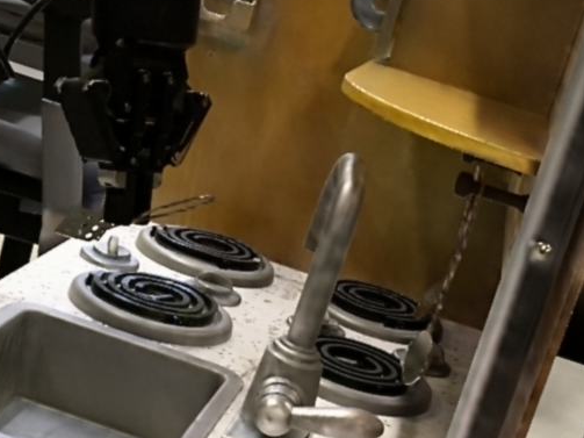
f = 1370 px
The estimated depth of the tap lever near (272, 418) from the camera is 82.6 cm.
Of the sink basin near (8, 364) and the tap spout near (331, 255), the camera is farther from the sink basin.
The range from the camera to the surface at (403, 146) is 132.5 cm.
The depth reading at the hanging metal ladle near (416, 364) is 92.4 cm.
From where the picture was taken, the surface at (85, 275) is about 110.2 cm away.
